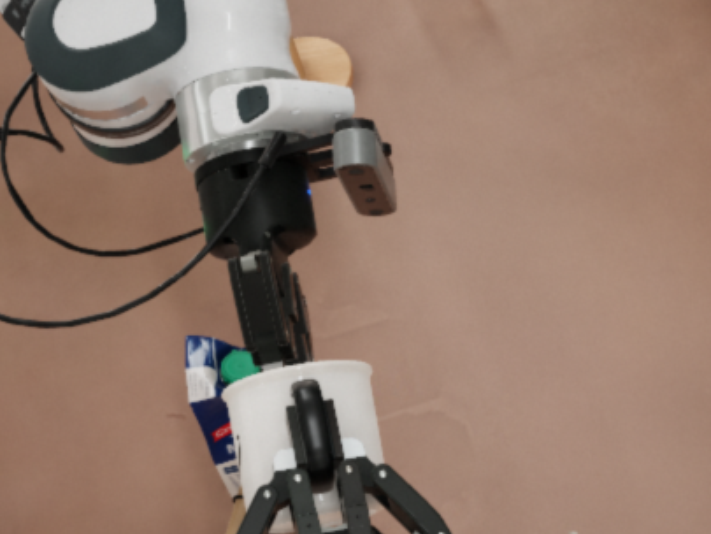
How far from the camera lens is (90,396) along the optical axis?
1525 mm

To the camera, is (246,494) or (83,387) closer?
(246,494)

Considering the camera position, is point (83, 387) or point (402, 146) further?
point (402, 146)

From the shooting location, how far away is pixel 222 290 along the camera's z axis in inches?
61.81

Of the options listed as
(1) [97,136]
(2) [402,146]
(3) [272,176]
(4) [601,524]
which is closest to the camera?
(3) [272,176]

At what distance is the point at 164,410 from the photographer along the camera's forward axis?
149.4cm

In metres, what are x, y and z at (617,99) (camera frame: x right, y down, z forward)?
(0.276, -0.177, 1.609)

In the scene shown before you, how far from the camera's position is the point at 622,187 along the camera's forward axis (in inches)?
60.41

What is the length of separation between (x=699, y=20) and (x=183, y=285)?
624mm

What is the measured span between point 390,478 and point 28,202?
951 mm

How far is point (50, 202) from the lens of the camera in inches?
67.11

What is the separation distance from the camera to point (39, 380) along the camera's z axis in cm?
155.2

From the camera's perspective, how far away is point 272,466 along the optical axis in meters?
0.875

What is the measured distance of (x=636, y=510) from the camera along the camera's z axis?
1313mm

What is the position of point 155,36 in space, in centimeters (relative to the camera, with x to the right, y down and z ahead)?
(-13.2, -15.3, 101.8)

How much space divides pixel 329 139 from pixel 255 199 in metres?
0.062

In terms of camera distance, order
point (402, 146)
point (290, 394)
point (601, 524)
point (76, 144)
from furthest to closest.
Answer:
1. point (76, 144)
2. point (402, 146)
3. point (601, 524)
4. point (290, 394)

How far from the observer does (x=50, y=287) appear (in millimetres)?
1627

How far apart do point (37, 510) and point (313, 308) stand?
12.89 inches

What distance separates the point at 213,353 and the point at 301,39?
594mm

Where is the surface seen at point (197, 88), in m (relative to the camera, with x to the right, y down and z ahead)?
(-0.105, -0.119, 1.024)

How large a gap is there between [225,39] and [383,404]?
511 mm
